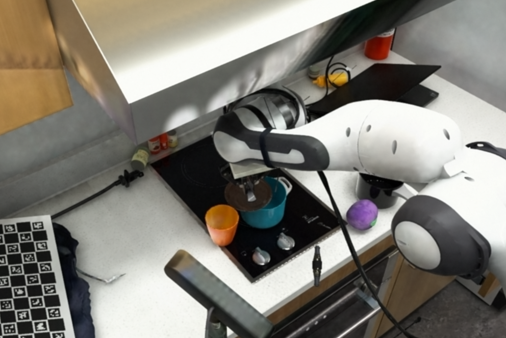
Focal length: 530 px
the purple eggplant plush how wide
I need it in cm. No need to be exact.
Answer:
8 cm
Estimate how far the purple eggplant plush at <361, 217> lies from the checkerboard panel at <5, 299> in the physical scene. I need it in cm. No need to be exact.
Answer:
83 cm
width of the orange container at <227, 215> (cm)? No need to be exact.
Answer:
7 cm
